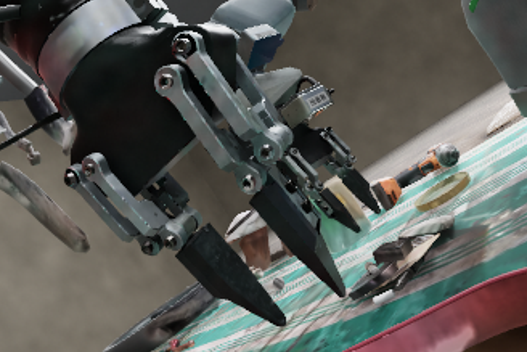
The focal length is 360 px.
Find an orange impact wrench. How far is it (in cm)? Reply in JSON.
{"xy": [450, 158], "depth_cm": 71.4}
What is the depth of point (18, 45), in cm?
9.7
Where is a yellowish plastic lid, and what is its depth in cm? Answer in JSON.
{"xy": [424, 200], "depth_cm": 63.9}
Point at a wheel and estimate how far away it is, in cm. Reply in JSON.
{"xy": [175, 312], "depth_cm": 90.4}
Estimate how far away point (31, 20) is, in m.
0.09
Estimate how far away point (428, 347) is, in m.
0.20
